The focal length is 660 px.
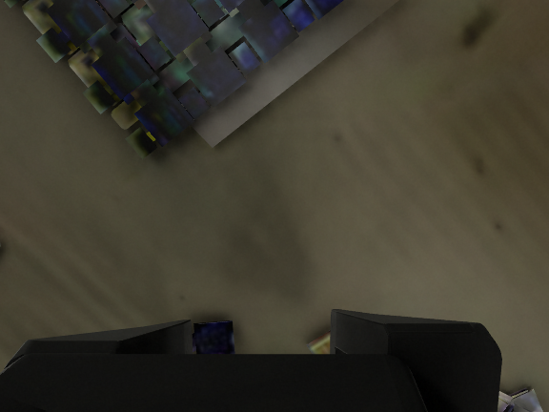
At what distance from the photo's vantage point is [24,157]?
0.19m

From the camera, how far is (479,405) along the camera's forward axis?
0.12 m

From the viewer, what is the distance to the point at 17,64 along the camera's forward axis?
182mm

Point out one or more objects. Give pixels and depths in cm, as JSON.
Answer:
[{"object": "circuit board panel", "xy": [178, 21], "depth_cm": 17.6}]

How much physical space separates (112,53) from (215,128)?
0.04 metres

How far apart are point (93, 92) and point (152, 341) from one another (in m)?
0.08

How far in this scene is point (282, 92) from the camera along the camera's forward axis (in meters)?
0.19

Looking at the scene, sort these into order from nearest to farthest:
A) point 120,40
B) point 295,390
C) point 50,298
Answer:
point 295,390, point 120,40, point 50,298

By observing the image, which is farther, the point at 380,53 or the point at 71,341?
the point at 380,53

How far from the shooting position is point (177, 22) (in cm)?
17.6

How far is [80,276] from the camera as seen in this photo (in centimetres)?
20.1

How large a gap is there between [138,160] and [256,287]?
2.12 inches

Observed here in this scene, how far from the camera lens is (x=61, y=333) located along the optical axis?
20.7cm

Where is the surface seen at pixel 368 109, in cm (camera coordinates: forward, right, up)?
(19.3, 2.8, 2.8)

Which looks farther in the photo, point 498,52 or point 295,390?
point 498,52

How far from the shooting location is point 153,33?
0.584 feet

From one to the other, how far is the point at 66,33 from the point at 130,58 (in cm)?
1.8

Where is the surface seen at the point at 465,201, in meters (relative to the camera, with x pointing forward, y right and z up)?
(0.203, 0.059, 0.001)
